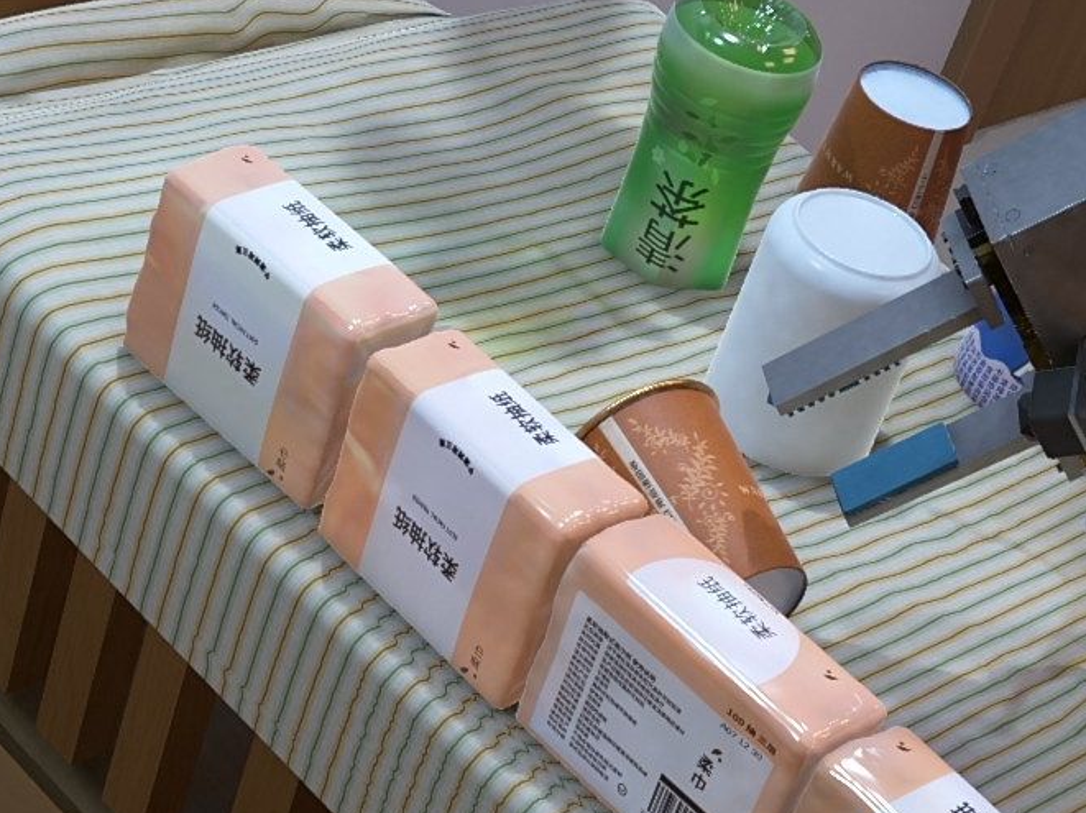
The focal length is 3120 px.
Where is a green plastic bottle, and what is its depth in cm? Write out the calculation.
Location: (733, 101)
Edges: (645, 112), (771, 162)
Apparent size = √((771 − 645)² + (162 − 112)²) = 136 px
Real size ≈ 5.7 cm
Depth = focal length × real size ÷ apparent size = 3120 × 5.7 ÷ 136 = 130.8 cm
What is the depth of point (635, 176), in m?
1.33
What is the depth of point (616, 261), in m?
1.35
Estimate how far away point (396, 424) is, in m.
1.10
